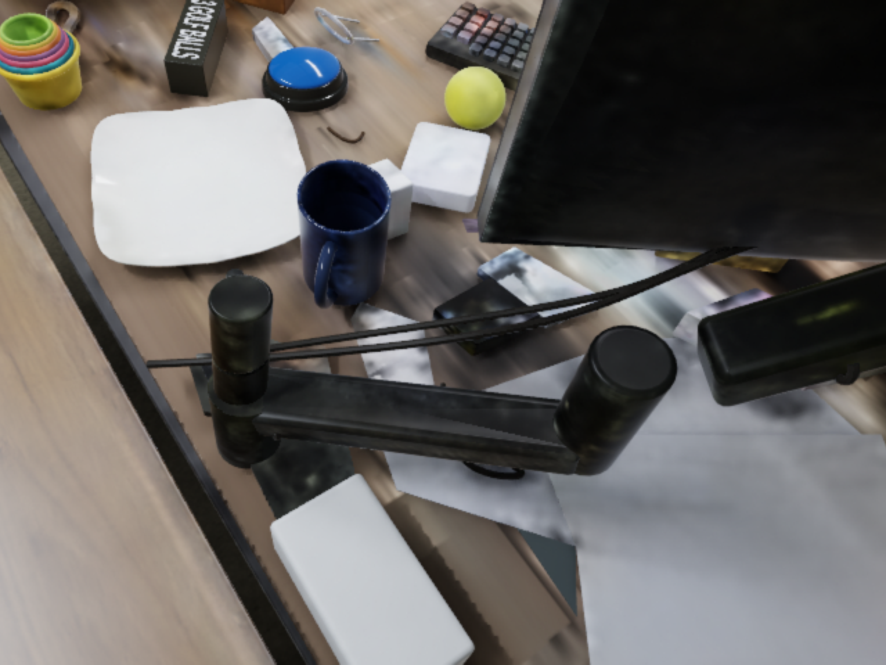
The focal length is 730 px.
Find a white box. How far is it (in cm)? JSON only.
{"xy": [374, 622], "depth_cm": 46.0}
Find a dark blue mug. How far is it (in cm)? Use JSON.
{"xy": [359, 201], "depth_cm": 64.2}
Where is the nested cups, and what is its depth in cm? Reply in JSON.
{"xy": [22, 60], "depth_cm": 71.6}
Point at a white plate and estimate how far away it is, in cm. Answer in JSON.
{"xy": [206, 200], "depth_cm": 70.6}
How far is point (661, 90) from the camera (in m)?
0.40
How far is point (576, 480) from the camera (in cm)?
56.7
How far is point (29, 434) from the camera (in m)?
0.51
